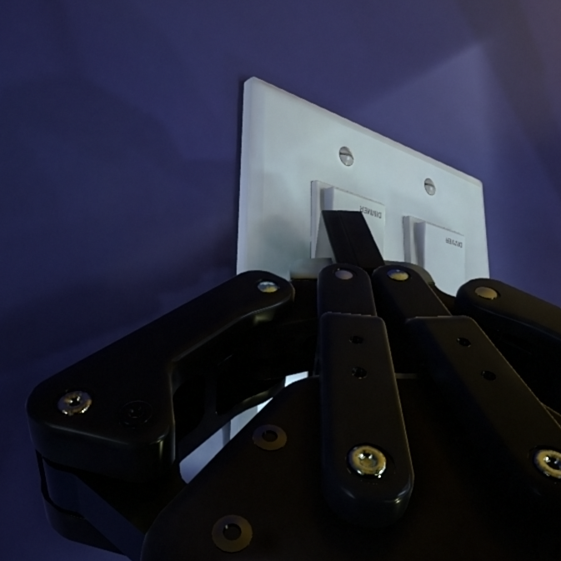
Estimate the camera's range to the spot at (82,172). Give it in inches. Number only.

5.5

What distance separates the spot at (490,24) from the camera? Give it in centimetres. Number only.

29.5

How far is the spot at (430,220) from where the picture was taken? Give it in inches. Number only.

8.7

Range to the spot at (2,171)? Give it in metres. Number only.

0.128

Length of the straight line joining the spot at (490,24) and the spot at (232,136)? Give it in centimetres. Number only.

19.7

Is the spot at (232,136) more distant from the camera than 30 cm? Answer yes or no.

no

